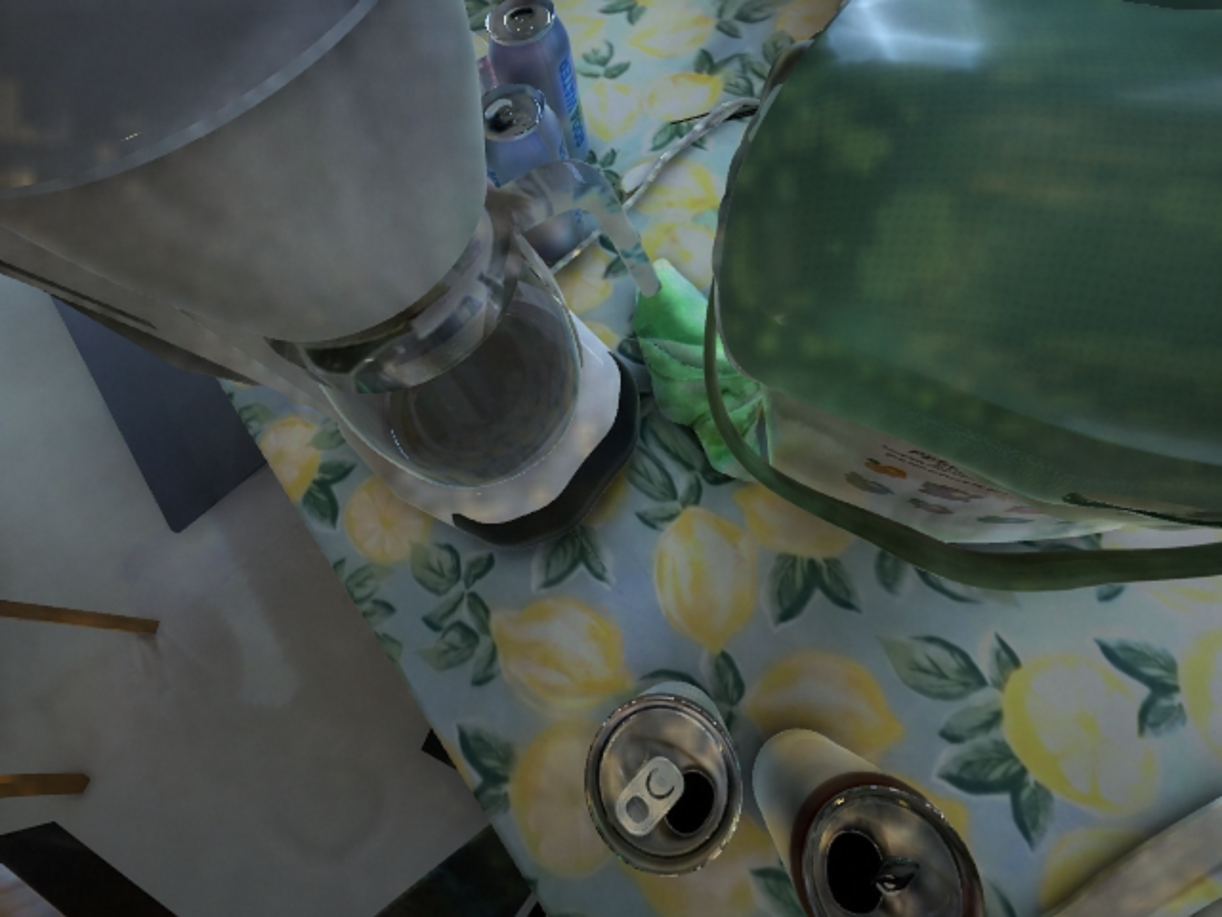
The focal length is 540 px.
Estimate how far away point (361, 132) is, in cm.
13.6
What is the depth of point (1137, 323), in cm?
15.2
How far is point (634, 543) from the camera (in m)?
0.379
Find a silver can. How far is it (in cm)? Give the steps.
Location: (669, 801)
Edges: (592, 819), (735, 748)
Apparent size = √((735 − 592)² + (819 − 748)²) = 160 px
True size ≈ 5.6 cm
Depth = focal length × true size ÷ apparent size = 540 × 5.6 ÷ 160 = 18.9 cm
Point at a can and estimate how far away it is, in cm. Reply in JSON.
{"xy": [862, 862], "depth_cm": 17.5}
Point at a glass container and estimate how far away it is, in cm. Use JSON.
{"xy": [474, 409], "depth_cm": 26.7}
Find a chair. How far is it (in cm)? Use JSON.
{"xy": [96, 618], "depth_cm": 116.3}
